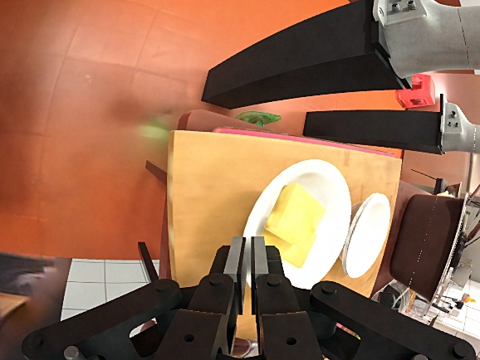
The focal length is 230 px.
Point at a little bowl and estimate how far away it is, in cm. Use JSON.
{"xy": [357, 265], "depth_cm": 23.0}
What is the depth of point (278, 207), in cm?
13.1
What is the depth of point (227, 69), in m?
0.692
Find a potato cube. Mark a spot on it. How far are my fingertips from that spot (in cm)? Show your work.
Where the fingertips would meet: pixel (248, 258), depth: about 11.2 cm
Potato cube: pixel (293, 201), depth: about 12.7 cm
Forward = object depth - fingertip depth = 12.7 - 11.2 = 1.5 cm
Right of the fingertips: about 2.5 cm
Down from the fingertips: about -2.9 cm
Total distance = sqrt(forward^2 + right^2 + down^2) = sqrt(1.5^2 + 2.5^2 + (-2.9)^2) = 4.1 cm
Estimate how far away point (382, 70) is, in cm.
32.6
